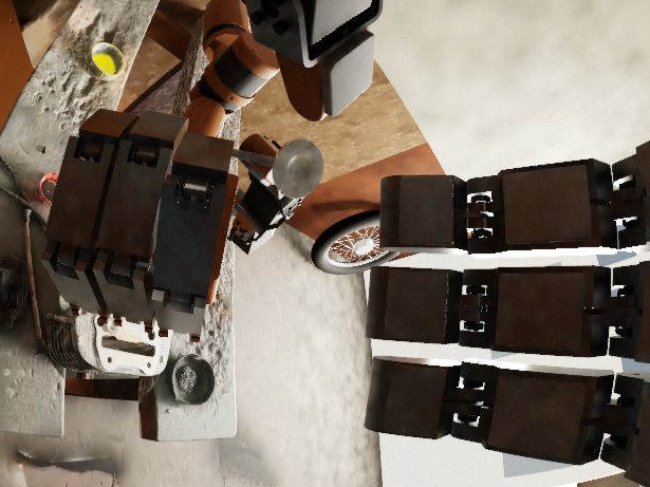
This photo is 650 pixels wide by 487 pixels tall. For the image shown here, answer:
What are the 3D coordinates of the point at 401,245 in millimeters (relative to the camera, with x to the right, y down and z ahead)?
(29, 1, 143)

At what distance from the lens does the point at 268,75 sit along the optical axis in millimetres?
413

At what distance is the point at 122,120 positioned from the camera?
0.680 ft

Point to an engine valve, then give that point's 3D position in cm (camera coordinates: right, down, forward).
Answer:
(304, 167), at (-0.9, -3.5, 17.0)

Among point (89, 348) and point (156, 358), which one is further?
point (156, 358)

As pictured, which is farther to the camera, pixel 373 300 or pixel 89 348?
pixel 89 348

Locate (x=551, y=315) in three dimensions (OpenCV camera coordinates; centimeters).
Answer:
(7.7, 2.4, 11.3)

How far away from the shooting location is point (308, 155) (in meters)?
0.168

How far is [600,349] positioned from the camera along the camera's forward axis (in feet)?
0.344

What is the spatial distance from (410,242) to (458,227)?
0.065 ft

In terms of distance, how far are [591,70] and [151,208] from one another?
5.267 feet

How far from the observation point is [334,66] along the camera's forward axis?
0.099 m

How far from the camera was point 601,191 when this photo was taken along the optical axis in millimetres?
108

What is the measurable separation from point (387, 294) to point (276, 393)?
165.5 centimetres

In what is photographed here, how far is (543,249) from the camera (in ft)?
0.392

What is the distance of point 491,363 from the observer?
13.2 cm

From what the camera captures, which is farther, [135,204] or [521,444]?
[135,204]

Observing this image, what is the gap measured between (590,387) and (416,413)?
63mm
